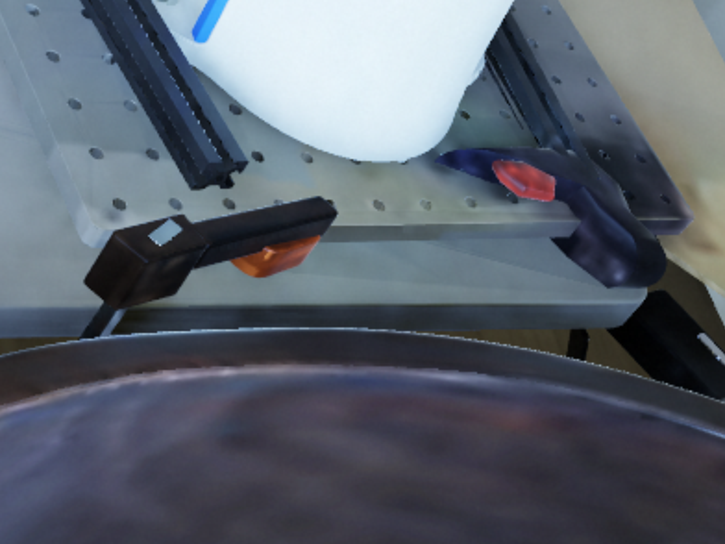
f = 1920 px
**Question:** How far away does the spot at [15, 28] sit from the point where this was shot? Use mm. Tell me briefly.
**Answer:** Roughly 772mm from the viewpoint.

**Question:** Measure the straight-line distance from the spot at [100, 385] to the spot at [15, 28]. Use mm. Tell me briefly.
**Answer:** Close to 219mm.

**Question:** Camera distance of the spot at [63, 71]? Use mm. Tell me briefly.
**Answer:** 769mm.

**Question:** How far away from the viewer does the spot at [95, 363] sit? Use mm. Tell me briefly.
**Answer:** Estimated at 608mm.

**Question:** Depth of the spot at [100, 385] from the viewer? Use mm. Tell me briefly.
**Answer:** Roughly 606mm from the viewpoint.

